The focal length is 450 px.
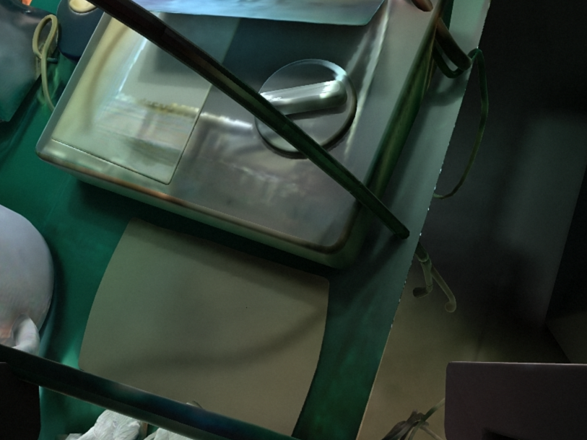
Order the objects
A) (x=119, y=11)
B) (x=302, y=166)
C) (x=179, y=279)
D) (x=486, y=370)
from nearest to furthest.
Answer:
1. (x=486, y=370)
2. (x=119, y=11)
3. (x=302, y=166)
4. (x=179, y=279)

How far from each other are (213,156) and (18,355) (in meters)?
0.110

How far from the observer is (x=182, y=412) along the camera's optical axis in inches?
4.03

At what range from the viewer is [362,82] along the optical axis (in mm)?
165

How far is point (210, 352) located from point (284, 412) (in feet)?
0.123

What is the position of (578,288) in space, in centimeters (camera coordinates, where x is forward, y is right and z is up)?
(65.0, 39.3, -9.5)

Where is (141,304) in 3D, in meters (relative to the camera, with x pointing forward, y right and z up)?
(0.195, -0.066, -0.037)

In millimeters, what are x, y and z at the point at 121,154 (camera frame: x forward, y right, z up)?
(183, -71, 27)

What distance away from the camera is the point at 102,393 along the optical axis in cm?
8.6

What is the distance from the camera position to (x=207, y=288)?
189 millimetres

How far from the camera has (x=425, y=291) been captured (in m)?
0.300

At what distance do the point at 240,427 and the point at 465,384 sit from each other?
66 millimetres

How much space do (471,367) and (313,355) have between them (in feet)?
0.333

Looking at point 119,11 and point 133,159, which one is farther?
point 133,159

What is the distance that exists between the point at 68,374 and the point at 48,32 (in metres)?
0.234

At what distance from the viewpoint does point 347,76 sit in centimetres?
16.4

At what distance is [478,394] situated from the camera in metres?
0.073

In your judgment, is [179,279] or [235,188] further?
[179,279]

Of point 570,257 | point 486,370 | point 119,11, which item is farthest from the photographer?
point 570,257

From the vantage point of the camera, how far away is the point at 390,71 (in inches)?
6.43

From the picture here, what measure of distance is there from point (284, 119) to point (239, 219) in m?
0.055

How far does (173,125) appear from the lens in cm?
18.0
